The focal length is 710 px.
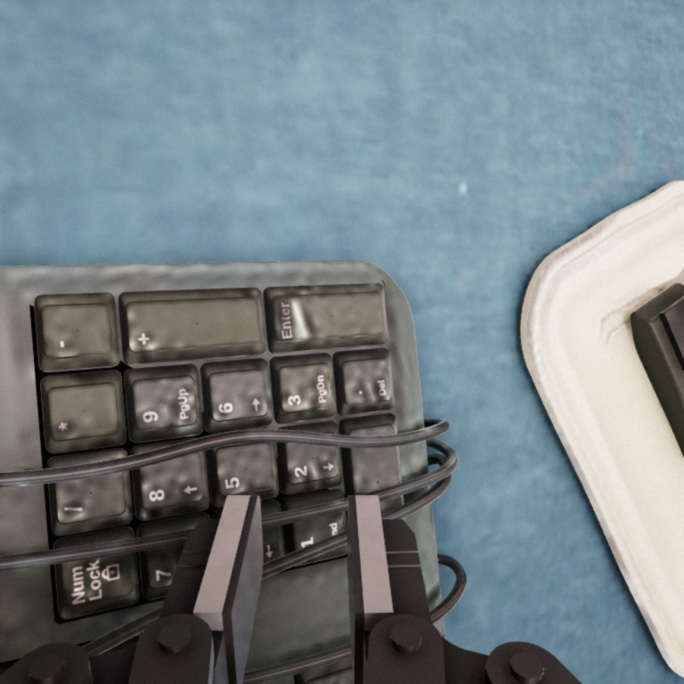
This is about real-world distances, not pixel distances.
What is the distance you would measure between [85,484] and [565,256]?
0.18m

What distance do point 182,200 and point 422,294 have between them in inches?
3.29

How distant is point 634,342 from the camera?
0.27 m

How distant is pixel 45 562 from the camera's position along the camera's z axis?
0.16 m

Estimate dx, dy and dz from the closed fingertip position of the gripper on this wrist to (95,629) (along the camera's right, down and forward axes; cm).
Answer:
(-5.0, 2.3, 1.5)

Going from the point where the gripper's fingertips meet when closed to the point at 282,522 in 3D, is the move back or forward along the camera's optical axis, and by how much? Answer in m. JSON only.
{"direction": "forward", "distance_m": 0.029}

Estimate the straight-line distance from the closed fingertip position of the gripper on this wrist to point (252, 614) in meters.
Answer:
0.02

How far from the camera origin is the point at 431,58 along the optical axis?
24.4cm

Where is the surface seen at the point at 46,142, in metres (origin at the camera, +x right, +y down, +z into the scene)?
(-0.079, -0.053, 0.189)

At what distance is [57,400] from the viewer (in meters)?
0.16

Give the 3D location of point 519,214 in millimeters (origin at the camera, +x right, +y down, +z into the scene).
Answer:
(64, -46, 256)

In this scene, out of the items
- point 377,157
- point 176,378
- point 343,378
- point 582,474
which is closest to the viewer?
point 176,378

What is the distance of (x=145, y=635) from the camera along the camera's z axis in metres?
0.12

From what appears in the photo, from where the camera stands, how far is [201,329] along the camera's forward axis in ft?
0.59

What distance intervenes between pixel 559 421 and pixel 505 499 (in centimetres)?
3.3

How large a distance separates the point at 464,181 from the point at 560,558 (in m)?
0.14

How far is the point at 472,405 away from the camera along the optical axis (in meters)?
0.24

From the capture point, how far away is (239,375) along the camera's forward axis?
0.603 ft

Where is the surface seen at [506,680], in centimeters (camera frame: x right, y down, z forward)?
(2.5, 5.1, 10.7)

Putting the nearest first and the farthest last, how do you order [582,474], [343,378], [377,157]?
[343,378] → [377,157] → [582,474]

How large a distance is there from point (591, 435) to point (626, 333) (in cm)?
4.4

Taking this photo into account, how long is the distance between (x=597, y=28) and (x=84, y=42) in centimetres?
19.7

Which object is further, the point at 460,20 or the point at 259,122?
the point at 460,20

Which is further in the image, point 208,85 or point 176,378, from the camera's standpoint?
point 208,85

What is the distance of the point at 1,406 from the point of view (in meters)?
0.16

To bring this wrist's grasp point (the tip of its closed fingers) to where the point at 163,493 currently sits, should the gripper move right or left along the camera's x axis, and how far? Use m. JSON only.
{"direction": "left", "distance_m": 0.035}
